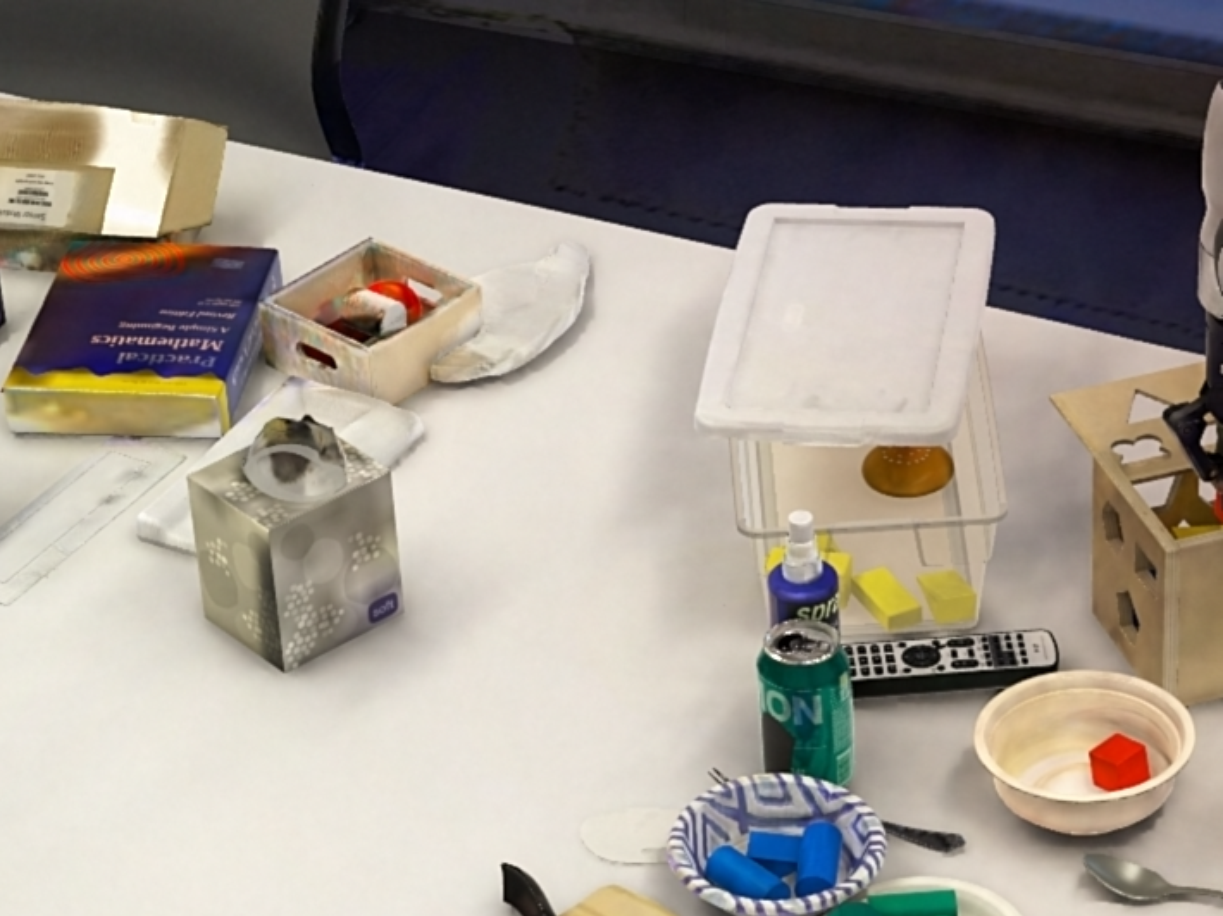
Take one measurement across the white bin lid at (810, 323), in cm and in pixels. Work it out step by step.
Real size ≈ 20.5 cm
Edge pixels: (716, 319), (980, 331)
Size in pixels = √((980 - 716)² + (331 - 319)²) = 264 px
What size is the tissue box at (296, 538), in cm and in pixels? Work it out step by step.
Real size ≈ 18.3 cm
Edge pixels: (281, 418), (312, 659)
Size in pixels = √((312 - 281)² + (659 - 418)²) = 243 px
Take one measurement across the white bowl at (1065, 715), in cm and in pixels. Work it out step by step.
Real size ≈ 14.9 cm
Edge pixels: (977, 752), (1193, 752)
Size in pixels = 1193 - 977 = 216 px
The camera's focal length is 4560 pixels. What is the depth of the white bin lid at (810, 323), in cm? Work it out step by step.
Distance from the camera = focal length · real size / size in pixels = 4560 · 20.5 / 264 = 354.1 cm
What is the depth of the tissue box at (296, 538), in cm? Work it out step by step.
Distance from the camera = focal length · real size / size in pixels = 4560 · 18.3 / 243 = 343.4 cm
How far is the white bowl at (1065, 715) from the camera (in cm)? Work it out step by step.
Distance from the camera = focal length · real size / size in pixels = 4560 · 14.9 / 216 = 314.6 cm
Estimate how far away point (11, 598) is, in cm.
356.4
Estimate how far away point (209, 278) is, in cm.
384.0
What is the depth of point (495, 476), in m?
3.641
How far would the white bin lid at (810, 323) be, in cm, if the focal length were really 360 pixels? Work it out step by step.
Distance from the camera = focal length · real size / size in pixels = 360 · 20.5 / 264 = 28.0 cm
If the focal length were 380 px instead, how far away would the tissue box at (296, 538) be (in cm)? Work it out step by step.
Distance from the camera = focal length · real size / size in pixels = 380 · 18.3 / 243 = 28.6 cm
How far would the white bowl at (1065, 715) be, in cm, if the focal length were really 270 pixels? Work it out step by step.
Distance from the camera = focal length · real size / size in pixels = 270 · 14.9 / 216 = 18.6 cm
